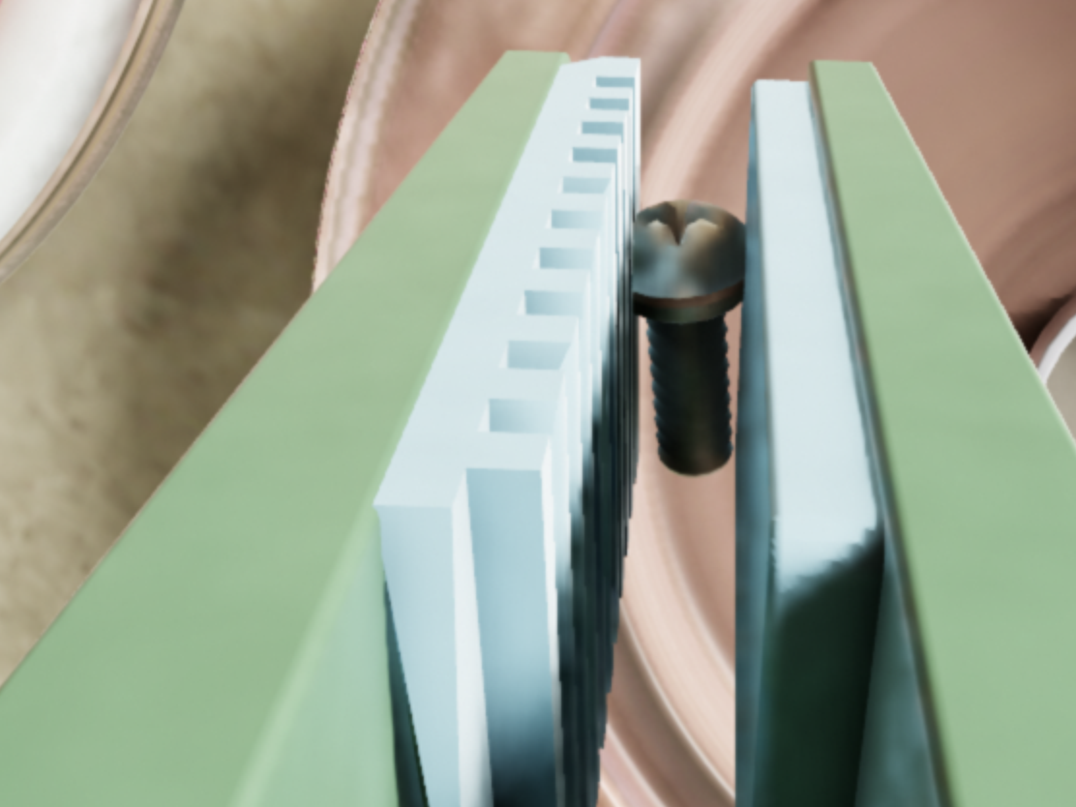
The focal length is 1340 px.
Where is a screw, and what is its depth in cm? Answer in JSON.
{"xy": [693, 388], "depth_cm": 7.7}
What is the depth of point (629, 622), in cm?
16.4
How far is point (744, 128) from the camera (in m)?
0.163
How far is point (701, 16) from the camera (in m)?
0.143
